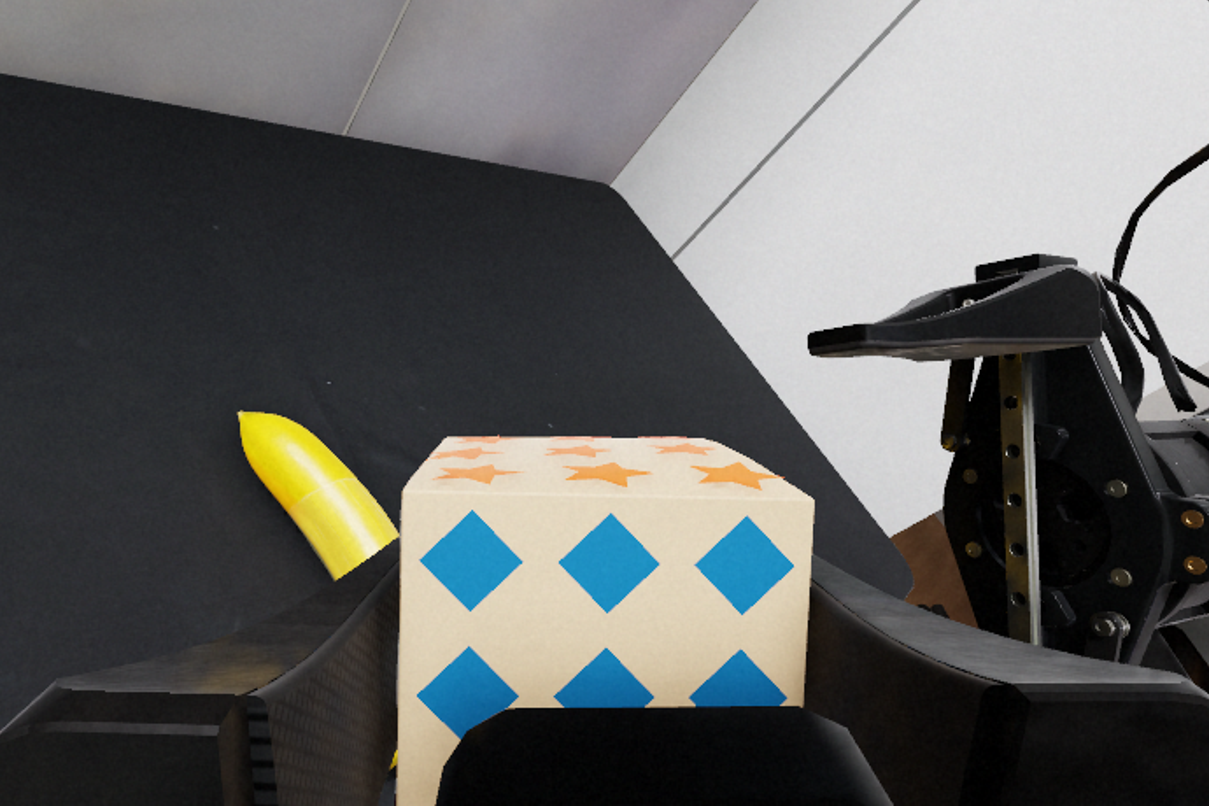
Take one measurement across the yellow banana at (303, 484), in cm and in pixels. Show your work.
Actual size ≈ 3.5 cm
Opposite edges: (279, 502), (339, 459)
Size in the image = sqrt((339 - 279)^2 + (502 - 459)^2) = 74 px
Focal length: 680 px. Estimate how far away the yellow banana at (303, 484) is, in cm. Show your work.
Depth = focal length * actual size / size in the image = 680 * 3.5 / 74 = 32.2 cm
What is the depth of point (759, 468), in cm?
10.5
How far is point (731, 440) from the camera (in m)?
0.659
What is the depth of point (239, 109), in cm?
52.3
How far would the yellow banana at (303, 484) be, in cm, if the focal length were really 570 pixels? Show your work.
Depth = focal length * actual size / size in the image = 570 * 3.5 / 74 = 27.0 cm
